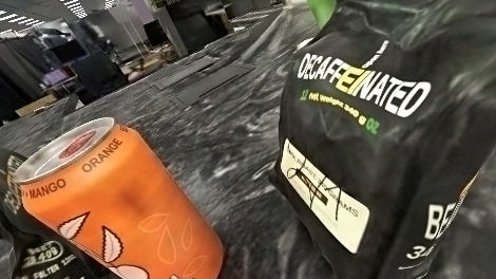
> How far from the camera would you say the large black bag at (398, 173) is in mm?
103
> Work out how long the orange drink can at (68, 193) is. Use mm.
156
> How far away from the viewer does the orange drink can at (68, 193) sit in mm?
112
> Using depth, how far is the large black bag at (398, 173) from the orange drink can at (68, 193) in mm?
158
